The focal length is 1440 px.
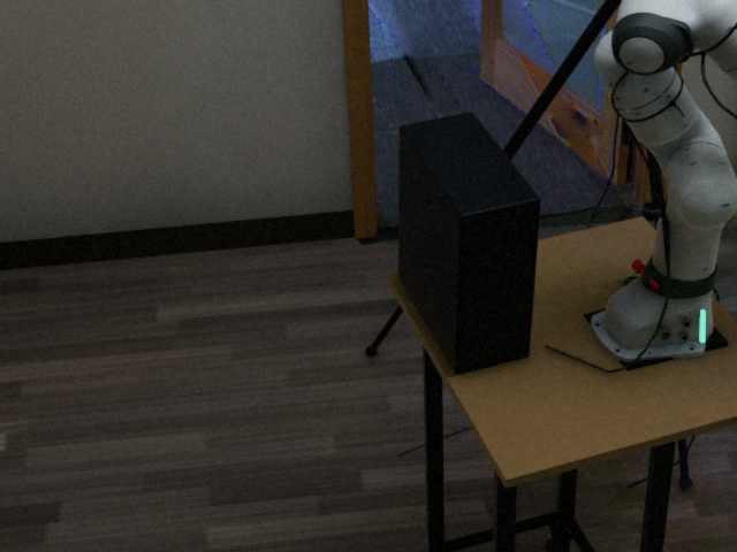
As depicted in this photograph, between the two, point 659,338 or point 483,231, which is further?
point 659,338

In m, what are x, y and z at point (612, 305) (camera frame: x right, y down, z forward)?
(0.438, 0.053, 2.586)

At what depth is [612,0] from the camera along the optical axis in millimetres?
3037

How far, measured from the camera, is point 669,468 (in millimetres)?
2587

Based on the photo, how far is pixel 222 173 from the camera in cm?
411.3

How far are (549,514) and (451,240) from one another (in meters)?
0.991

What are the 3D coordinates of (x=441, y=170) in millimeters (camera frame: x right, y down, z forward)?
(124, -179, 2437)

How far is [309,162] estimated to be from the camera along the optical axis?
412.4cm

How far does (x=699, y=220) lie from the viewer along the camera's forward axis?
2349 mm

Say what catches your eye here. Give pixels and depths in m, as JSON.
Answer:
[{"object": "computer", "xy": [465, 276], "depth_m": 2.399}]

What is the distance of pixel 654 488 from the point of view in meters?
2.612

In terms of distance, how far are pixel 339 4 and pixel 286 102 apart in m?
0.329

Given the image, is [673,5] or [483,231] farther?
[483,231]

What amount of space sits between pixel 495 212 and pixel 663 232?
12.27 inches

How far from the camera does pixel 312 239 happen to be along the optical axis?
14.037 feet

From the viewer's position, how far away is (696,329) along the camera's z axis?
100.75 inches

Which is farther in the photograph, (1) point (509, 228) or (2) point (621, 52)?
(1) point (509, 228)

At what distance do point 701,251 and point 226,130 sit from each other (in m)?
1.877
